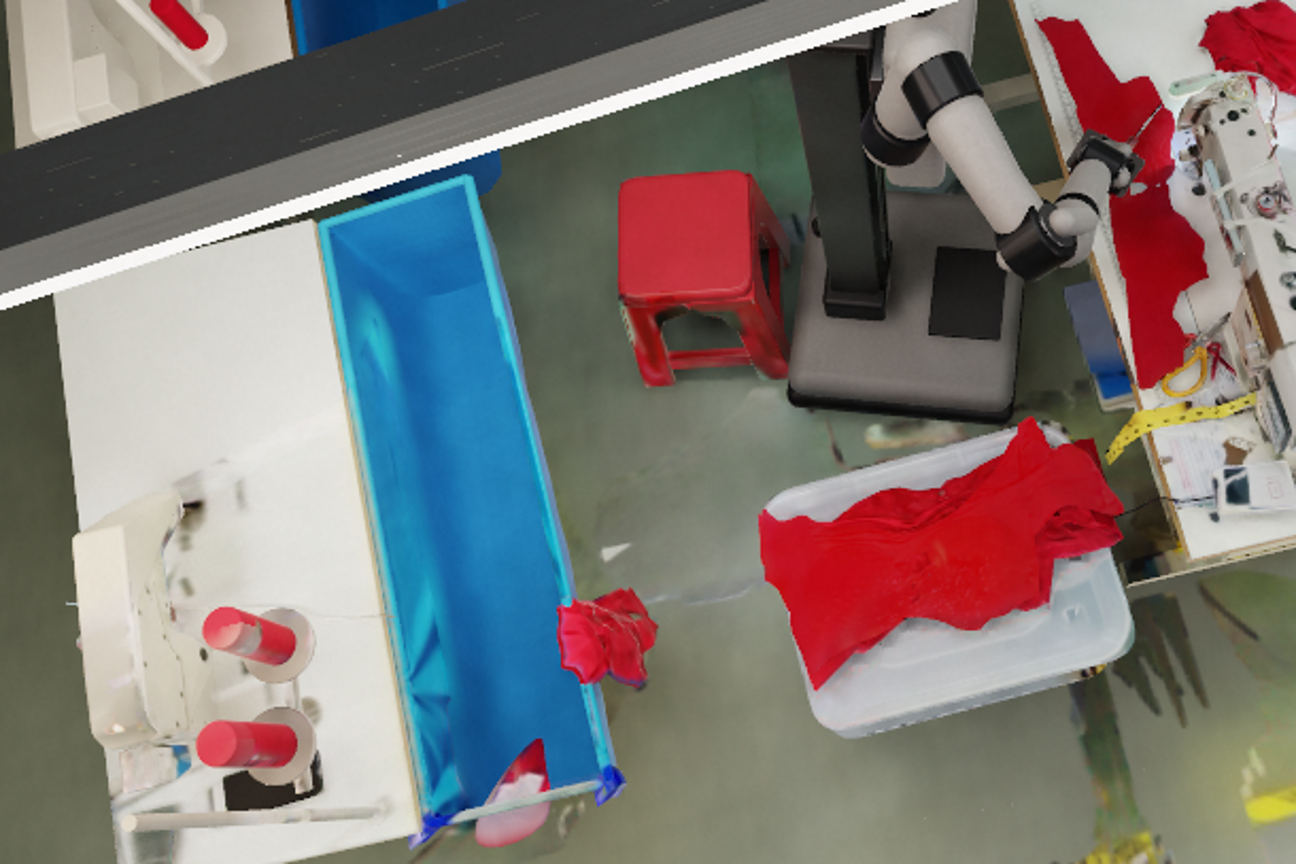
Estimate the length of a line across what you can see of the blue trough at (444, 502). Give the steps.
Physical size ≈ 30.4 cm
Opposite edges: (369, 518), (550, 480)
Apparent size = √((550 - 369)² + (518 - 480)²) = 185 px
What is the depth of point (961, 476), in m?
2.211
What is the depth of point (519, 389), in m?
2.228
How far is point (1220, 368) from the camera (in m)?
2.081
